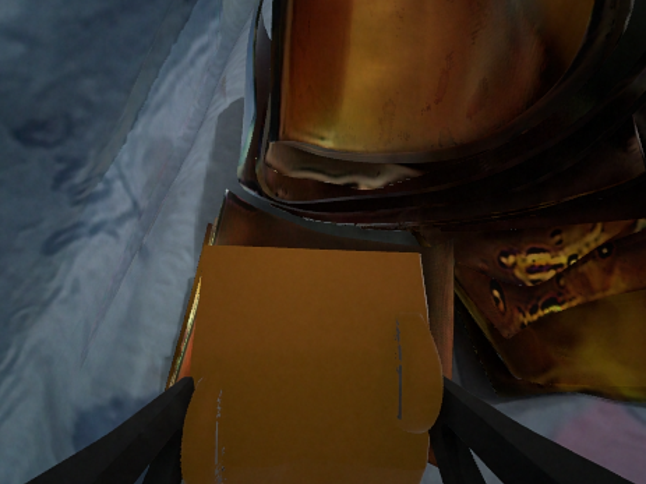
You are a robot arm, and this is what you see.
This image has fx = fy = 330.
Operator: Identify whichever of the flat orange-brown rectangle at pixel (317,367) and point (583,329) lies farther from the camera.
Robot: point (583,329)
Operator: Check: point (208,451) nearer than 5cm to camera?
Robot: No
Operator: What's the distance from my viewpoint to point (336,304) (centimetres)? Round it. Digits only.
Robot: 11
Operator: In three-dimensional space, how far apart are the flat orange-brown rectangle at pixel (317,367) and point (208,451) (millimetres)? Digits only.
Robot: 39
